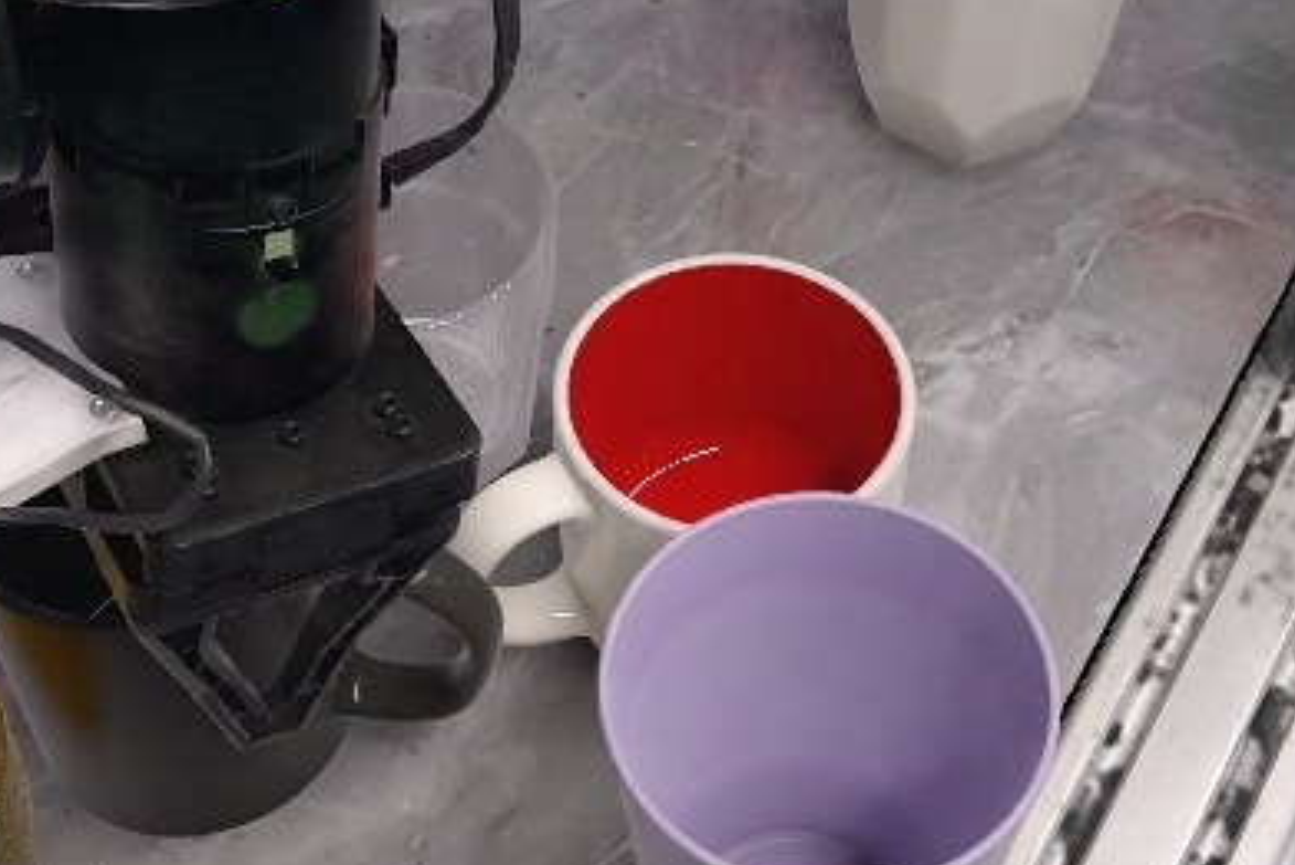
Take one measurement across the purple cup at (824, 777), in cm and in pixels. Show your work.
Physical size ≈ 8.4 cm
Edges: (629, 828), (1059, 717)
Size in pixels = sqrt((1059 - 629)^2 + (828 - 717)^2) = 444 px
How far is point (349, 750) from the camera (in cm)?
55.6
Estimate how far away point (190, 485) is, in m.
0.375
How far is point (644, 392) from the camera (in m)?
0.577
